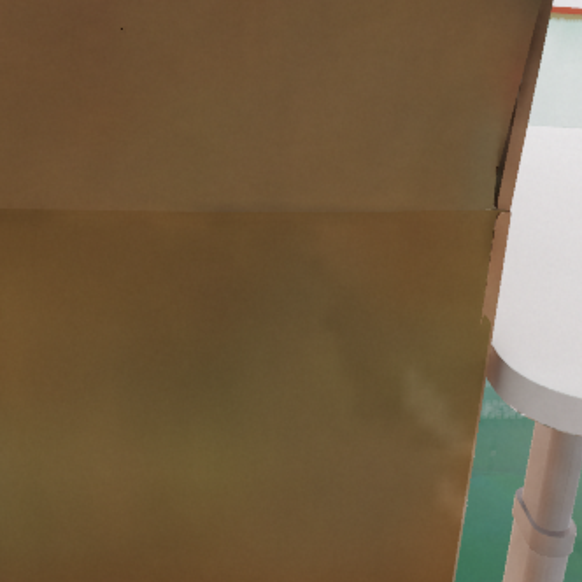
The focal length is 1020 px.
| camera depth of the surface at (x=83, y=412) | 434 mm |
| the surface at (x=25, y=97) distance from lens | 384 mm |
| the surface at (x=274, y=470)–the surface at (x=25, y=97) distance | 190 mm |
| the surface at (x=547, y=314)-the surface at (x=488, y=162) closer to camera | the surface at (x=488, y=162) |
